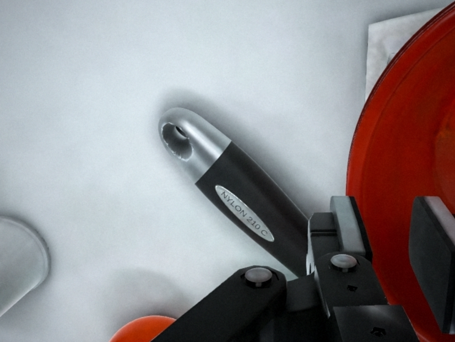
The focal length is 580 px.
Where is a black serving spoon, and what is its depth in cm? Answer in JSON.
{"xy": [271, 206], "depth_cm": 26.7}
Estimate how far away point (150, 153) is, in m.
0.294
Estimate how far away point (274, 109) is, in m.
0.278
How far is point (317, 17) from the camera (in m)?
0.261
